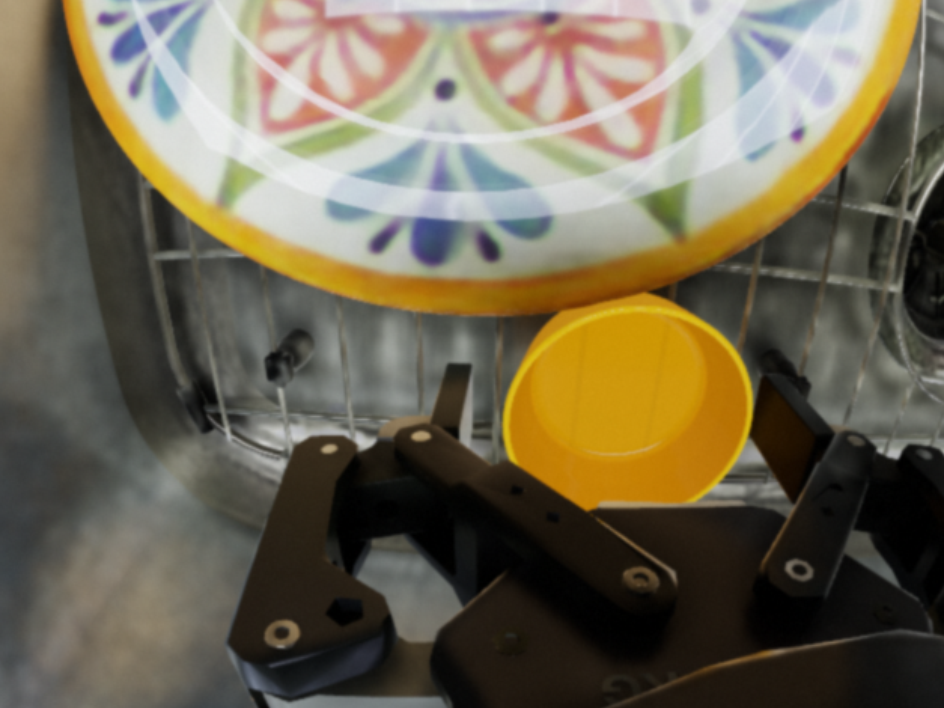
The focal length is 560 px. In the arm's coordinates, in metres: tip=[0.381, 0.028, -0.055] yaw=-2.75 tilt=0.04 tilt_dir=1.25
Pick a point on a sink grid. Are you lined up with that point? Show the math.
Sink grid: at (770, 365)
Going straight down, the gripper lands at: (609, 364)
Offset right in the picture ≈ 0.066 m
Offset up in the picture ≈ -0.006 m
Picture right, in the arm's axes = (cos(yaw), sin(yaw)) = (cos(-2.75), sin(-2.75)) = (-0.924, -0.382)
Picture up, in the arm's axes = (-sin(yaw), cos(yaw)) = (0.382, -0.924)
Move = offset right × picture right + offset up × picture up = 0.066 × (-0.924, -0.382) + (-0.006) × (0.382, -0.924) = (-0.063, -0.020) m
Goal = tip + move = (0.381, 0.028) + (-0.063, -0.020) = (0.318, 0.008) m
Distance to move = √((-0.063)² + (-0.020)²) = 0.066 m
Lined up (within 0.02 m)? 0.066 ≥ 0.02, so no
